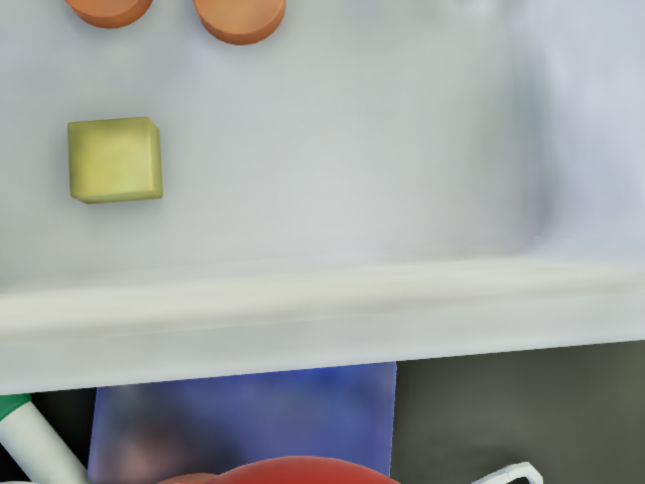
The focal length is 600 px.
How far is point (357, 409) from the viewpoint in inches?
8.45

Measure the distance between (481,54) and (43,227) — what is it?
0.18 metres

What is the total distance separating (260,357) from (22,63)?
6.93 inches

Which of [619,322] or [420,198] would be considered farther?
[420,198]

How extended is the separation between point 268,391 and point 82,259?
0.09 m

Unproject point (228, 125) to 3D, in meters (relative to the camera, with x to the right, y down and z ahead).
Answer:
(-0.037, -0.046, 0.237)

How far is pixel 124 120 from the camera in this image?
21.9 cm

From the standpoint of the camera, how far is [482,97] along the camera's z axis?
0.24 meters

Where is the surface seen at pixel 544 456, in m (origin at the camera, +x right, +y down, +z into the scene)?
(0.085, 0.082, 0.231)

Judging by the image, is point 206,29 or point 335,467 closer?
point 335,467

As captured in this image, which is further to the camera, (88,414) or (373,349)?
(88,414)

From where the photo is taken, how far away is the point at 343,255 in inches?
8.99

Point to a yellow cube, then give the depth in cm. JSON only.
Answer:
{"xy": [97, 160], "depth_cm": 21.8}

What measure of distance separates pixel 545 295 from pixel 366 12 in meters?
0.15

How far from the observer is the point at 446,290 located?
150 millimetres

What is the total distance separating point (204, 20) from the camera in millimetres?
231

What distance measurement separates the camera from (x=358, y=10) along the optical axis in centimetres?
24.4

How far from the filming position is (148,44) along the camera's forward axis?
0.24 m
